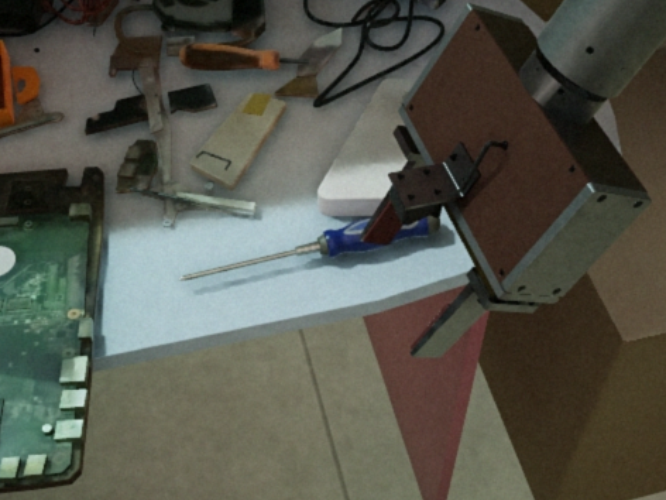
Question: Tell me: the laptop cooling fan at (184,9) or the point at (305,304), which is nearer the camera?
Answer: the point at (305,304)

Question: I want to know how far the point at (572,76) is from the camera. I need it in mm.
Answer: 460 mm

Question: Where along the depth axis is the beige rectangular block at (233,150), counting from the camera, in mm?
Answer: 754 mm

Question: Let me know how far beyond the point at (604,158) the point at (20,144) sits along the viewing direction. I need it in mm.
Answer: 303 mm

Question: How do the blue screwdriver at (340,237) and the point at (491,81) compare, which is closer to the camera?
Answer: the point at (491,81)

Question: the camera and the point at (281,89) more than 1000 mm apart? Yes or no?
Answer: no

